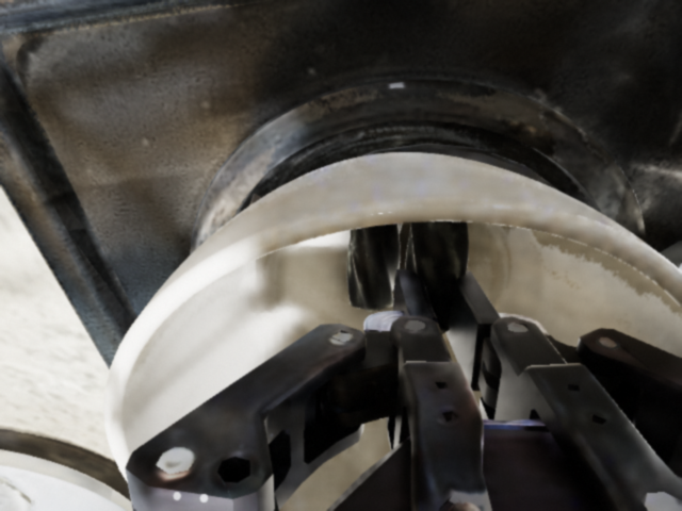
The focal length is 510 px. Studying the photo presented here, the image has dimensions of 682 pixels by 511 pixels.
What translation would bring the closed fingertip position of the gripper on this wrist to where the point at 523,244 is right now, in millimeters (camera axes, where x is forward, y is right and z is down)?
(5, 33, -18)

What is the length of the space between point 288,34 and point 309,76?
0.58 inches

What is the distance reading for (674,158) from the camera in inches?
7.37

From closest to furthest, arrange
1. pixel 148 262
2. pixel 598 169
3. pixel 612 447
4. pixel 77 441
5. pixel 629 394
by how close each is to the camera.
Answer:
pixel 612 447, pixel 629 394, pixel 598 169, pixel 148 262, pixel 77 441

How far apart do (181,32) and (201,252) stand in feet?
0.315

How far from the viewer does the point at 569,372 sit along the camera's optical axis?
0.325ft

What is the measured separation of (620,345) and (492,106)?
0.088m

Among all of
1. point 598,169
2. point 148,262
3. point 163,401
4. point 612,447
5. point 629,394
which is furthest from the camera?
point 148,262

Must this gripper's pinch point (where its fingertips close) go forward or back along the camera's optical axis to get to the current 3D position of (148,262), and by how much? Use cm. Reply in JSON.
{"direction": "forward", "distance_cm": 4.9}

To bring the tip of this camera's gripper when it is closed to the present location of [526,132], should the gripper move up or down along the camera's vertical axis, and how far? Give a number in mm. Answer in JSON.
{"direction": "up", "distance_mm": 56}

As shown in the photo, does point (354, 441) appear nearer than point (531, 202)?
No

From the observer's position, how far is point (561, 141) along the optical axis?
6.82 inches

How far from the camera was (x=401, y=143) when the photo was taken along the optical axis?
20.0cm

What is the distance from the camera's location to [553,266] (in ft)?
0.551

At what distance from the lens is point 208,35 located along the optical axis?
0.165 meters

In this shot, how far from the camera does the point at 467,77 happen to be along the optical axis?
0.562 ft

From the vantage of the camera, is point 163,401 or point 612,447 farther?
point 163,401

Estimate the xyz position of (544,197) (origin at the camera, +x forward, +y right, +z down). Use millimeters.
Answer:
(97, 39, -11)

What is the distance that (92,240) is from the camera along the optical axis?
0.210m

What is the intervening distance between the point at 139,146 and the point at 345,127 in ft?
0.255

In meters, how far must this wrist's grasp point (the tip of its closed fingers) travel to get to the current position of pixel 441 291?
0.013

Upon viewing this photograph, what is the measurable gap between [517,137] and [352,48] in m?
0.063

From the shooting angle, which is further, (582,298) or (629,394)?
(582,298)

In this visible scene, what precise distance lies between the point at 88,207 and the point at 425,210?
16.2cm

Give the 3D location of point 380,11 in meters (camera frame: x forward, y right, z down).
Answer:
(0.160, 0.013, -0.077)

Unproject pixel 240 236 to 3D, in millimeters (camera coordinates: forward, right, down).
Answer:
(97, -19, -4)

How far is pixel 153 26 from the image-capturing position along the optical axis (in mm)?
163
